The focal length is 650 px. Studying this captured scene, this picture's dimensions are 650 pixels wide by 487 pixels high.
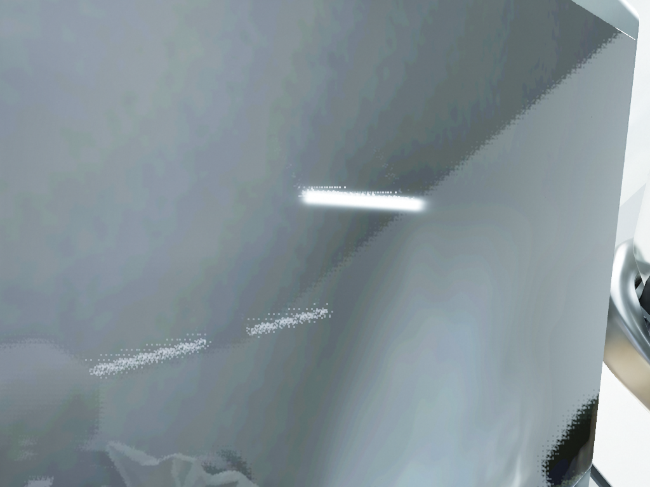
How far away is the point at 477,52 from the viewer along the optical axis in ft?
0.877

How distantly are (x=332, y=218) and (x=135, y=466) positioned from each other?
9.2 cm

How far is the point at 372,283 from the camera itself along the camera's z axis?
8.94 inches

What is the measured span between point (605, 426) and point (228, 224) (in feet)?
4.050

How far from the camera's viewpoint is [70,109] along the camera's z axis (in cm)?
13.2

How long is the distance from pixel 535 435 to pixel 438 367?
145 mm

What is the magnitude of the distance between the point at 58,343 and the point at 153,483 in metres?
0.048

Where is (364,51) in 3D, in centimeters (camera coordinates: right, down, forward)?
(1.3, -6.1, 20.7)

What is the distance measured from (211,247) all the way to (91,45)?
0.056 metres

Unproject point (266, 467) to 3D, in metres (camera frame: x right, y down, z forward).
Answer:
(-0.017, 0.067, 0.194)

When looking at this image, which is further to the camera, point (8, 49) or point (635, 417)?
point (635, 417)

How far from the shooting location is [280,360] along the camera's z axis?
193 mm

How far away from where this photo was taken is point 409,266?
0.245m

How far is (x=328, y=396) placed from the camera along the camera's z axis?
214 millimetres

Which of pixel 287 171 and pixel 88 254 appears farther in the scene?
pixel 287 171

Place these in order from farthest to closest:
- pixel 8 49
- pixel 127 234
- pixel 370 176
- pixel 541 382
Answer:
1. pixel 541 382
2. pixel 370 176
3. pixel 127 234
4. pixel 8 49

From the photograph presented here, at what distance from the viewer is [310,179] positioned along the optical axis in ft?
0.636

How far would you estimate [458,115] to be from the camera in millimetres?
261

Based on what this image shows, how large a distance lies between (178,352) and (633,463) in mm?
1252

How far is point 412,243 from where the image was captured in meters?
0.245

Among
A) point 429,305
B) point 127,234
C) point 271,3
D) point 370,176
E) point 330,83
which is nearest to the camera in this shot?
point 127,234

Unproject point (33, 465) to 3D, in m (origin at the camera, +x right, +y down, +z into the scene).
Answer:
(-0.061, 0.046, 0.135)

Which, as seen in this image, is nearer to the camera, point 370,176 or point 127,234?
point 127,234
